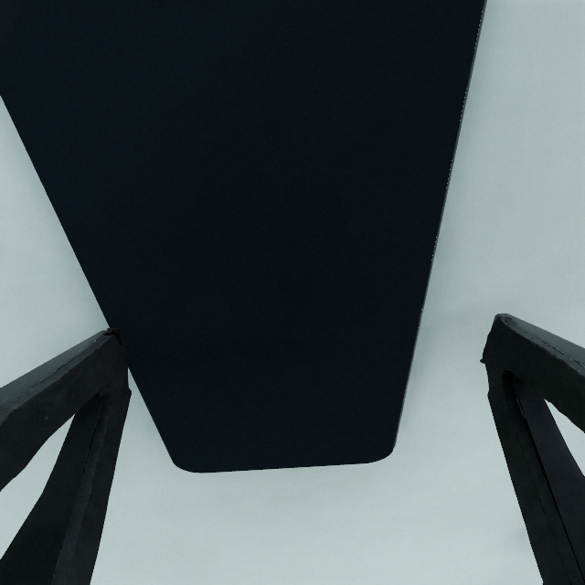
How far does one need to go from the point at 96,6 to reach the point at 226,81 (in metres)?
0.020

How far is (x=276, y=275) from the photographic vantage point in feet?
0.298

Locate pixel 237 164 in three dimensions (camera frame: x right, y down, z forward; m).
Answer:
(-0.010, -0.023, 0.074)

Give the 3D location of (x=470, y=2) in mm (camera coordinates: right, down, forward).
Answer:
(26, -43, 60)

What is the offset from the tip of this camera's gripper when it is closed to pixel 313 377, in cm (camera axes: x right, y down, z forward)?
(0.3, 1.1, 1.1)

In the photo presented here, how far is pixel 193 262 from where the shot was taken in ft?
0.288

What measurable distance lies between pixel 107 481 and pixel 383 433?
83 mm

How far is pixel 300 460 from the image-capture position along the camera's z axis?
0.466 ft

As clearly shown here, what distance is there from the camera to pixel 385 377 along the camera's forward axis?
11.5 centimetres

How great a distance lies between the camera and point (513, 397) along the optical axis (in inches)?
3.59

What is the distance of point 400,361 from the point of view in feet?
0.363

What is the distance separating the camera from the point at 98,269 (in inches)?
3.46

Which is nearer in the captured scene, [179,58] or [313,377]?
[179,58]

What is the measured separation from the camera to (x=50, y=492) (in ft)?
0.276

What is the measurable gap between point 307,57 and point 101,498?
96 millimetres

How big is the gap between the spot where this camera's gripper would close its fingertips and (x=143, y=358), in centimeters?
4.2

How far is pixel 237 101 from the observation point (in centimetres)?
6.7

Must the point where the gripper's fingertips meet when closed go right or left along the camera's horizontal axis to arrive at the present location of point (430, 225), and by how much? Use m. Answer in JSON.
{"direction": "right", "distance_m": 0.026}

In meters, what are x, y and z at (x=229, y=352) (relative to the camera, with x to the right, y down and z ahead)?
(-0.016, 0.016, 0.106)

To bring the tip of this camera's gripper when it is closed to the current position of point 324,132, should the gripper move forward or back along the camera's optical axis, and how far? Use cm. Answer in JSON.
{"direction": "back", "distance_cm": 3.1}

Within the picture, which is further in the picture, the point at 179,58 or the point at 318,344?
the point at 318,344

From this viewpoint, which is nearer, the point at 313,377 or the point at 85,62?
the point at 85,62

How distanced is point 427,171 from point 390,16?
0.087 feet
